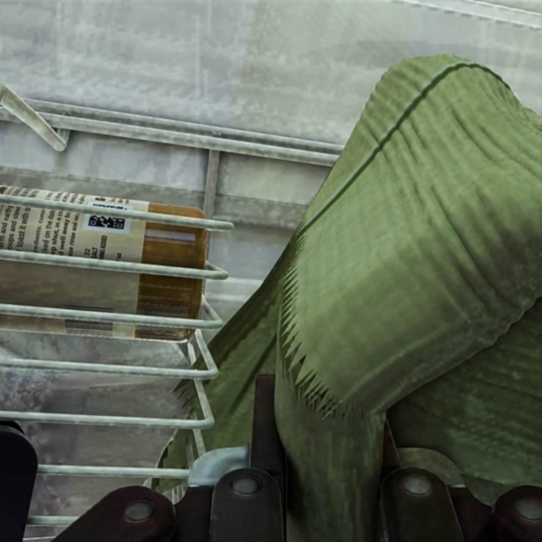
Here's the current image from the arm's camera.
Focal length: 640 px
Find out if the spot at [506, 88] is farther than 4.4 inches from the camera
Yes

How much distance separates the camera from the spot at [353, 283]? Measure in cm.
About 11.4 centimeters

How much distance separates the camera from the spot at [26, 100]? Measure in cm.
About 26.1 centimeters

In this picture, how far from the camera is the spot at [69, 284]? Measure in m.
About 0.180 meters

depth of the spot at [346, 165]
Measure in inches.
About 7.1 inches

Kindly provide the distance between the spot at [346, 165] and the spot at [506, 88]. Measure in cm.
About 4.5 centimeters

